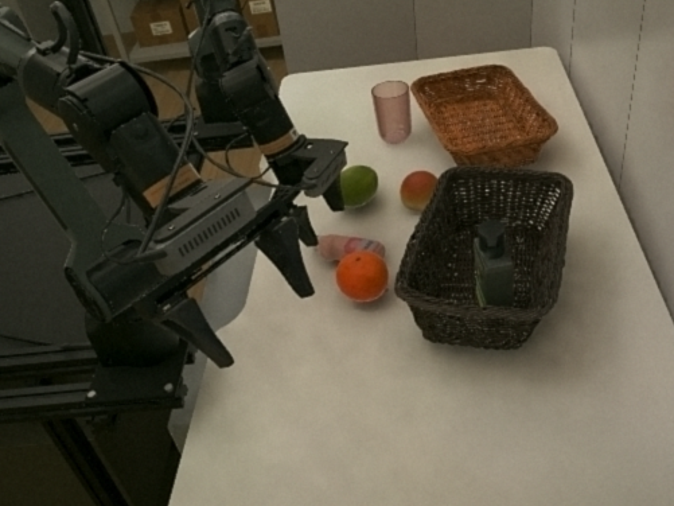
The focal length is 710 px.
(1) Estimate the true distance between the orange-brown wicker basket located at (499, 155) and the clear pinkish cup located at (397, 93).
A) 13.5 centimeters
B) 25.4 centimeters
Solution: B
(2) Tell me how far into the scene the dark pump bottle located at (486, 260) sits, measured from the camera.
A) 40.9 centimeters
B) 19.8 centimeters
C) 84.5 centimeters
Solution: C
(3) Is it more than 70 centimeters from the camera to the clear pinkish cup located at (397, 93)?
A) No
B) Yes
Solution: B
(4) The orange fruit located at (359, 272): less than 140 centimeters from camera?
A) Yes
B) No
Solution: A
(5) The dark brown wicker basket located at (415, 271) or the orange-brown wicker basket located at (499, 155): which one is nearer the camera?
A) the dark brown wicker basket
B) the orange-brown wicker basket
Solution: A
